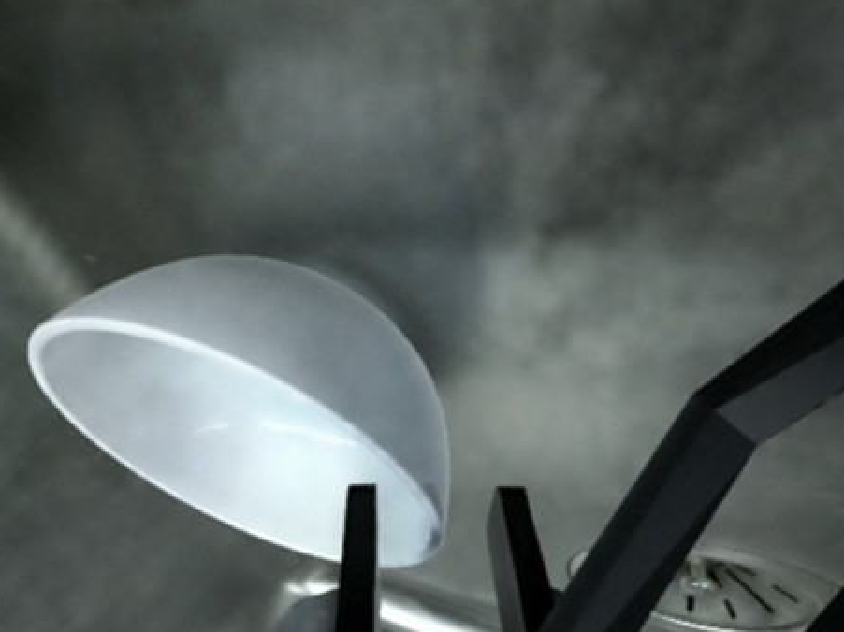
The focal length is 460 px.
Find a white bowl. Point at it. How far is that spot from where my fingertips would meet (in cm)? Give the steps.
Where the fingertips would meet: pixel (434, 509), depth: about 11.9 cm
White bowl: pixel (330, 399), depth: about 8.4 cm
Ahead = object depth - fingertip depth = 8.4 - 11.9 = -3.5 cm
Right of the fingertips: about -2.2 cm
Down from the fingertips: about -3.0 cm
Straight-line distance = sqrt(ahead^2 + right^2 + down^2) = sqrt((-3.5)^2 + (-2.2)^2 + (-3.0)^2) = 5.1 cm
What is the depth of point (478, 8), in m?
0.074
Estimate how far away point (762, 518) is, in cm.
15.1
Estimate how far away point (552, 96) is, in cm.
8.0
